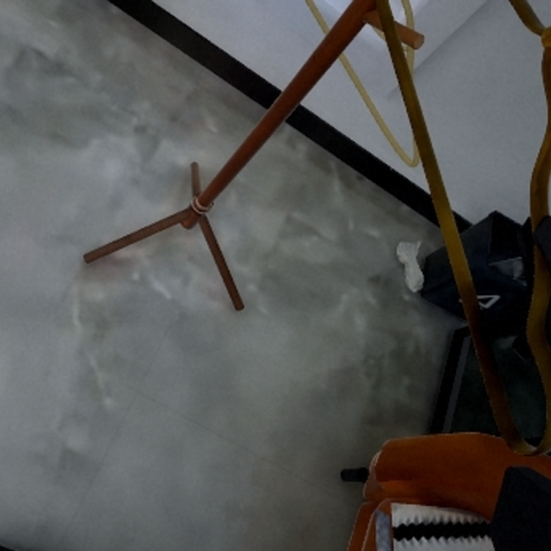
To center point 392,37 on the tool axis, the gripper moves 0.119m right and 0.047m up.
The approach-axis offset between the TCP and the gold clothes hanger at 423,135 is 0.331m.
Lining my fingers up with the gold clothes hanger at 423,135 takes a sideways move of 0.134m right.
The z-distance from the camera to point 392,37 is 0.410m.
